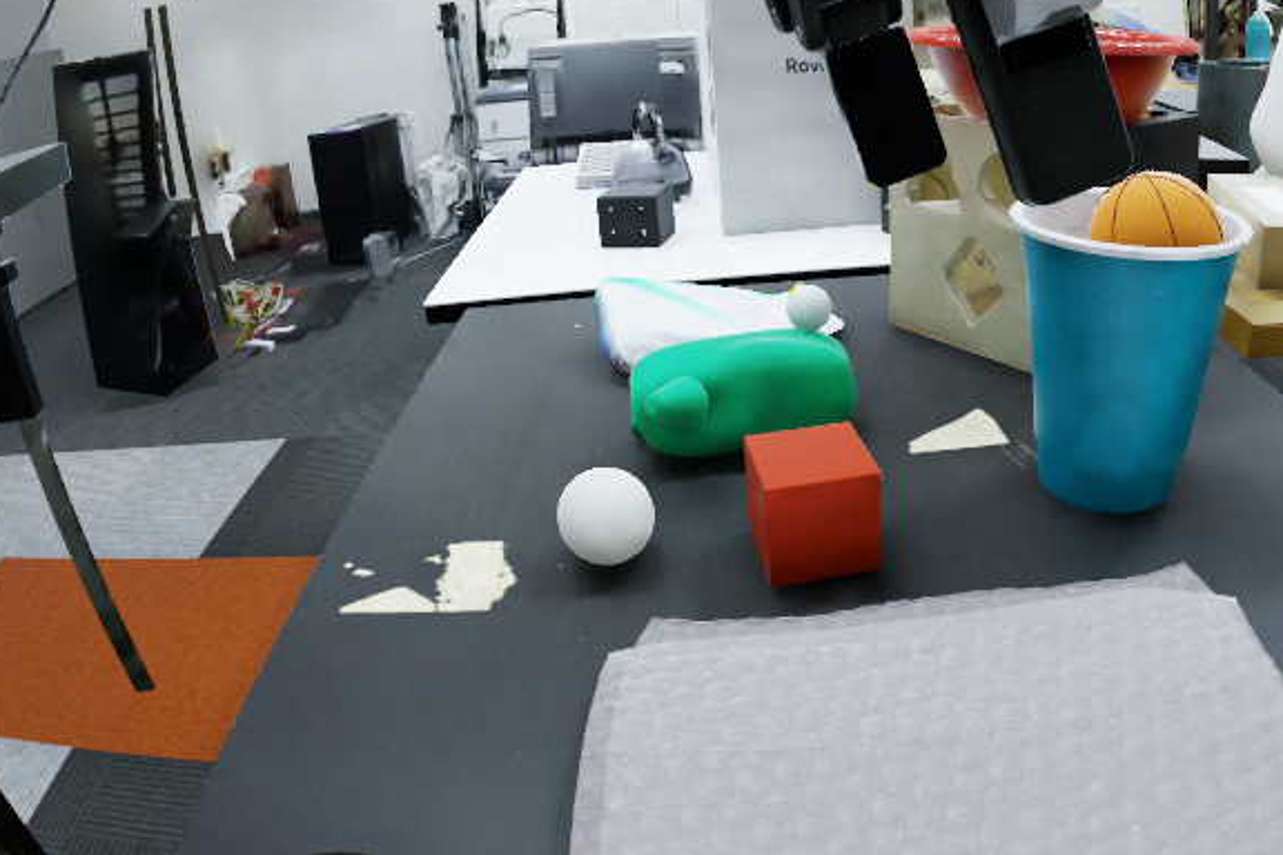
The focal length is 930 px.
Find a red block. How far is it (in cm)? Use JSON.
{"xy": [814, 519], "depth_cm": 33.6}
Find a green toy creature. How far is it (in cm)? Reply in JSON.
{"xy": [696, 395], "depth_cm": 40.5}
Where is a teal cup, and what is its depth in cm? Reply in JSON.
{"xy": [1139, 381], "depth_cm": 34.2}
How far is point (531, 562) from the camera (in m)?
0.367
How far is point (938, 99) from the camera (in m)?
1.453
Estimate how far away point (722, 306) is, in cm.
60.0
